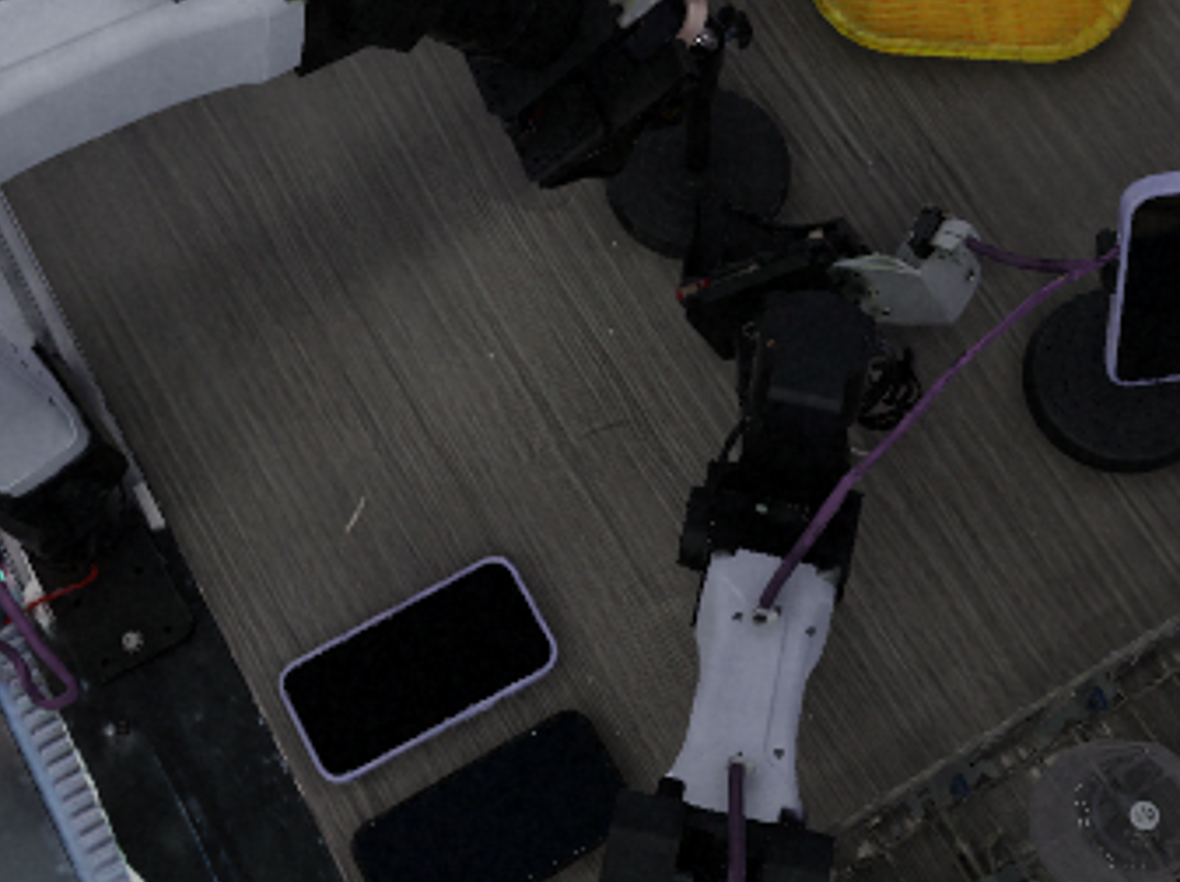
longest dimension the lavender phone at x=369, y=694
At its longest, the lavender phone at x=369, y=694 measures roughly 5.9 inches.
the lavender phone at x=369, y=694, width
A grasp on the lavender phone at x=369, y=694 requires a jaw opening of about 3.0 inches.
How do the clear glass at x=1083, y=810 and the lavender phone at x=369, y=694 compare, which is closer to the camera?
The nearer to the camera, of the clear glass at x=1083, y=810 and the lavender phone at x=369, y=694, is the clear glass.
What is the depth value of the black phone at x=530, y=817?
The camera depth at the black phone at x=530, y=817 is 40.7 inches.
